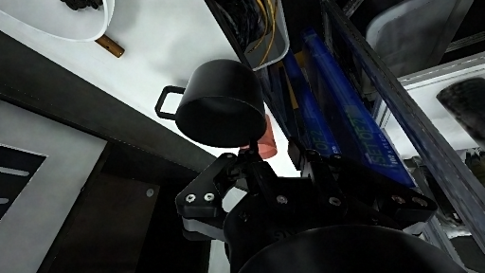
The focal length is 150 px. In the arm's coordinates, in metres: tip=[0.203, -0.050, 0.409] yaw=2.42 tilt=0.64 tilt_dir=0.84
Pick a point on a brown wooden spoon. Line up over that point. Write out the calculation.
Brown wooden spoon: at (116, 52)
Going straight down, the gripper lands: above the image
Gap right in the image ≈ -0.201 m
Gap up in the image ≈ 0.043 m (measured parallel to the ground, though from here the point appears below the landing spot)
Image right, in the arm's axes = (cos(yaw), sin(yaw)) = (cos(2.42), sin(2.42)) = (-0.751, 0.661)
Image up, in the arm's axes = (-sin(yaw), cos(yaw)) = (-0.661, -0.751)
Move = gap right · image right + gap up · image up = -0.201 · (-0.751, 0.661) + 0.043 · (-0.661, -0.751) = (0.123, -0.165) m
Target = tip + move = (0.203, -0.050) + (0.123, -0.165) = (0.326, -0.215) m
Length of the move = √(0.123² + (-0.165)²) = 0.206 m
Already lined up (within 0.02 m)? 0.206 ≥ 0.02, so no
